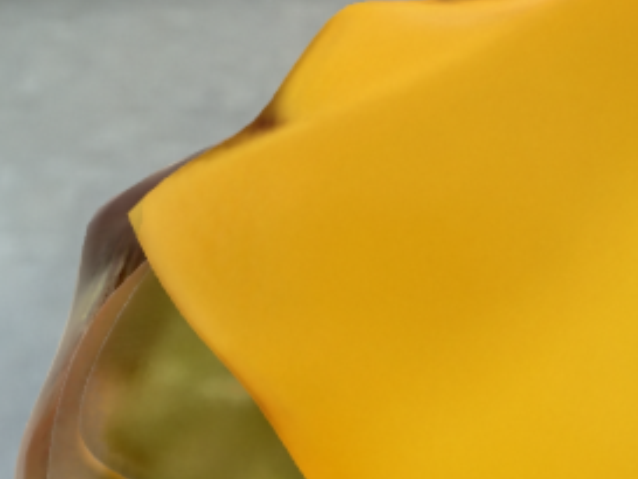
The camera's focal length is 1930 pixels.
Prompt: How far is the spot at pixel <534, 101> from me, looking through this camera?
Response: Around 21 centimetres.

Prompt: The spot at pixel <494, 12> closer than 40 centimetres to the lens?
Response: Yes.

Prompt: does the spot at pixel <99, 325> sit further than 44 centimetres away from the lens
Response: No.

Prompt: Not the pixel distance, the real one: how far is the spot at pixel <66, 353> from the spot at pixel <625, 143>?
Response: The distance is about 7 centimetres.

Prompt: What's the z-distance of the spot at pixel <625, 143> from the camera?
Response: 21 centimetres.

Prompt: Depth estimate for the spot at pixel <66, 353>, please.
Response: Somewhere near 22 centimetres.

Prompt: How far away from the viewer does the spot at pixel <522, 141> sit?
Response: 21 centimetres from the camera.

Prompt: Quick sanity check: the spot at pixel <288, 148> more than 45 centimetres out from the camera?
Response: No.

